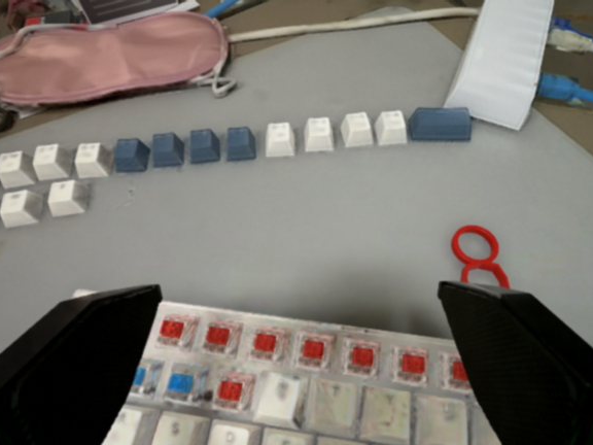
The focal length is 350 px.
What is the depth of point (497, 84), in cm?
21.3
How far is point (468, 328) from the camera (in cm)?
8.5
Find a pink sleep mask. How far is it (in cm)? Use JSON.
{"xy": [112, 54], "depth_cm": 24.8}
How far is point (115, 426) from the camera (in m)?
0.12
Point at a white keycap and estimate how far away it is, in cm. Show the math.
Pixel: (281, 394)
Edge pixels: (276, 426), (284, 373)
Span in pixels = sqrt((284 - 276)^2 + (426 - 373)^2) = 54 px
True span: about 1.9 cm
Distance from the camera = focal length * true span / span in pixels = 350 * 1.9 / 54 = 12.3 cm
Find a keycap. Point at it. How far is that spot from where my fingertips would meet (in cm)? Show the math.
Where the fingertips would meet: at (301, 293), depth: about 10.5 cm
Keycap: at (91, 159), depth: about 20.3 cm
Forward = object depth - fingertip depth = 20.3 - 10.5 = 9.8 cm
Right of the fingertips: about -12.5 cm
Down from the fingertips: about -6.6 cm
Straight-line distance = sqrt(forward^2 + right^2 + down^2) = sqrt(9.8^2 + (-12.5)^2 + (-6.6)^2) = 17.2 cm
